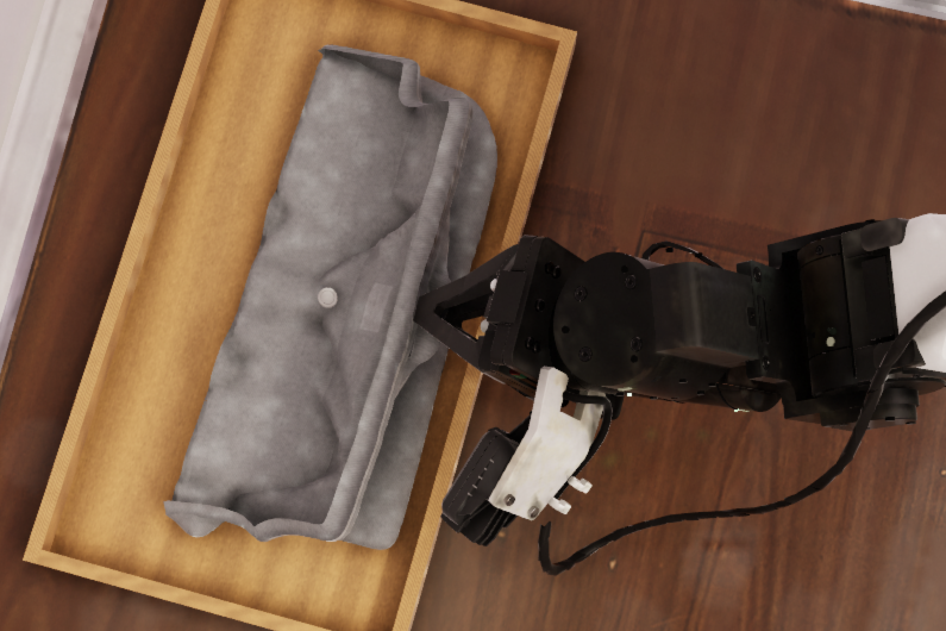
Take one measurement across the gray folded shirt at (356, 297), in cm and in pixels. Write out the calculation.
Actual size ~ 27.2 cm
Edge pixels: (274, 538), (431, 79)
Apparent size = sqrt((431 - 274)**2 + (538 - 79)**2) = 485 px
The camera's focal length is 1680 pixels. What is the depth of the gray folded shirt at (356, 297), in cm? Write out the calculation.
Depth = focal length * actual size / apparent size = 1680 * 27.2 / 485 = 94.2 cm
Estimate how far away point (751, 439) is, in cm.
94.8
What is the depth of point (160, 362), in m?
0.944
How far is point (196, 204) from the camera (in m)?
0.961
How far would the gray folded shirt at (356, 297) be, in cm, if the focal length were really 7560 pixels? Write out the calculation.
Depth = focal length * actual size / apparent size = 7560 * 27.2 / 485 = 424.0 cm
